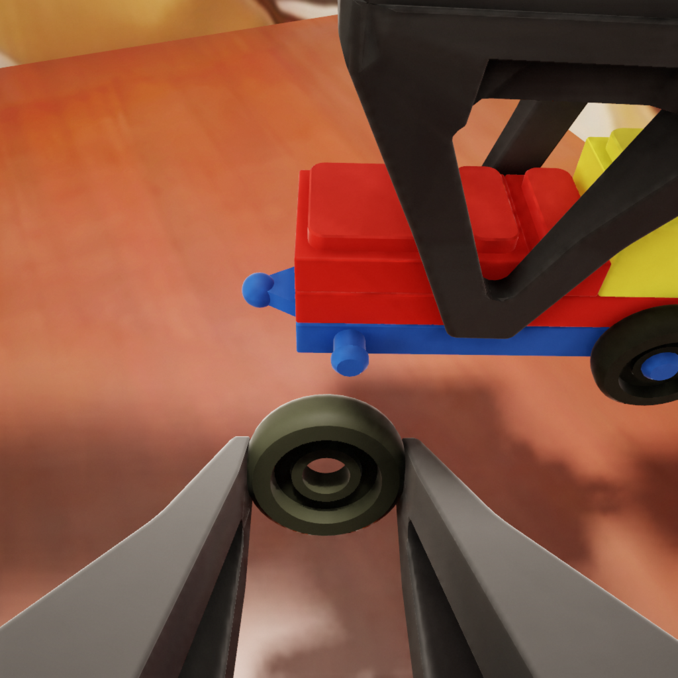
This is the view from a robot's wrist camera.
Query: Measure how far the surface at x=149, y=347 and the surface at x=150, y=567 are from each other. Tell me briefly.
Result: roughly 8.2 inches
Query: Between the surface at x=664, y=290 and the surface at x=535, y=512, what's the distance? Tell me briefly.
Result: It comes to 4.5 inches.
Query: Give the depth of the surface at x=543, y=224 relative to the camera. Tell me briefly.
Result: It's roughly 5.1 inches from the lens.
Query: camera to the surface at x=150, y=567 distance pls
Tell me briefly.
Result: That's 2.6 inches.
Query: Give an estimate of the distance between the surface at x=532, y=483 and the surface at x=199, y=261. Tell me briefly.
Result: About 7.0 inches.
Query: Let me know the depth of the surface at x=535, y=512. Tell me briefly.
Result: Roughly 8.7 inches from the viewpoint.
